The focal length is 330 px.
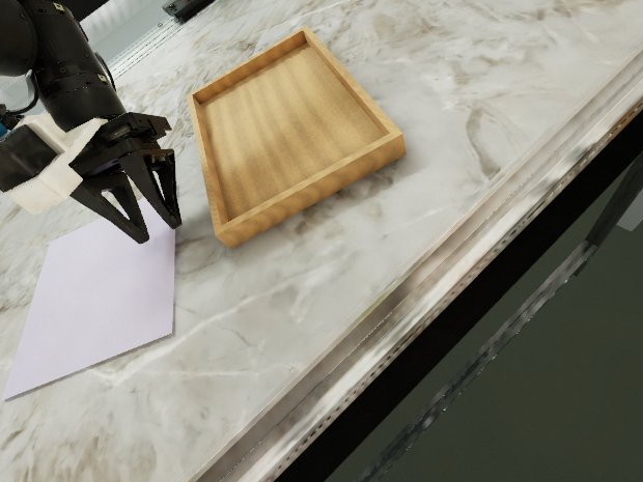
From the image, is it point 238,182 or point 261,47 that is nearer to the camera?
point 238,182

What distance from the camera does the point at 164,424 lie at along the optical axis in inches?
9.98

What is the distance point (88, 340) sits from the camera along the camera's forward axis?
1.055 ft

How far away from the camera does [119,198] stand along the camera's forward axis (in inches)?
13.32

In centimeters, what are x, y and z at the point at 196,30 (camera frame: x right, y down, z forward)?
(-24.1, -40.6, 63.5)

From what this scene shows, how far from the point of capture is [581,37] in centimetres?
30.4

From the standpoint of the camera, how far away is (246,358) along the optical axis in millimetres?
258

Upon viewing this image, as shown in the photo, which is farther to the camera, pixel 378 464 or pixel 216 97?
pixel 378 464

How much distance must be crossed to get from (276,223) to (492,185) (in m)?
0.189

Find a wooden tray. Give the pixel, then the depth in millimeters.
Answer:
(385,151), 295 millimeters

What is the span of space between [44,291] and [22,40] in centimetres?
27.3

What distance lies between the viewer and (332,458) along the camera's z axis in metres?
0.268

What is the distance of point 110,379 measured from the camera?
0.956 ft

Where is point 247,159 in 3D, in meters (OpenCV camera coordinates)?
(-0.083, -0.092, 0.369)

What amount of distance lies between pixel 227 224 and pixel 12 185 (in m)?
0.145

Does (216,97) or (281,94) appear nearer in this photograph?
(281,94)

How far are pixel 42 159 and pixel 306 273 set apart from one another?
0.199m

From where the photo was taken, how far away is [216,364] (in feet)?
0.866
